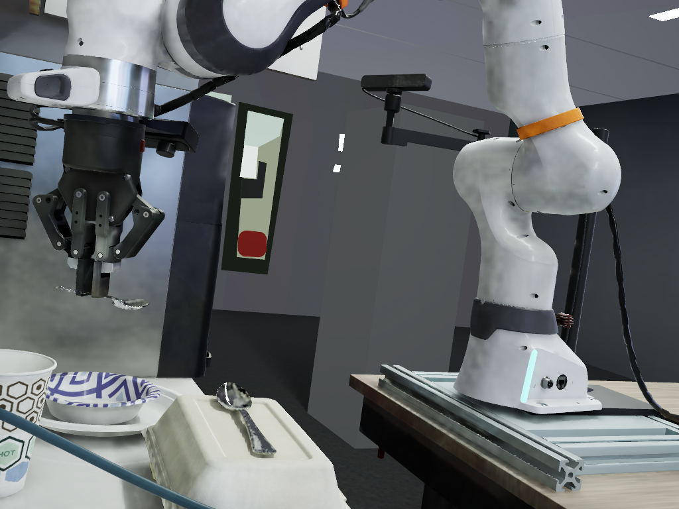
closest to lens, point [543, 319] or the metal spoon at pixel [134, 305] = The metal spoon at pixel [134, 305]
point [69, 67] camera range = 64.1 cm
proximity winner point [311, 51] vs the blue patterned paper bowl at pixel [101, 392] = The blue patterned paper bowl at pixel [101, 392]
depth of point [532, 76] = 93.1 cm
